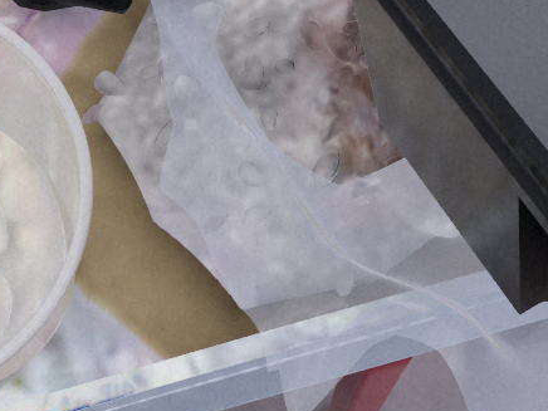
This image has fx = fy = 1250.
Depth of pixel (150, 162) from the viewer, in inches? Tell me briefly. Maybe 21.5 in.
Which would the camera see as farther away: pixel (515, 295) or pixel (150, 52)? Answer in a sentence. I think pixel (150, 52).
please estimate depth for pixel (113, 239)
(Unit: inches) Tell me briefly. Depth: 23.5 in.
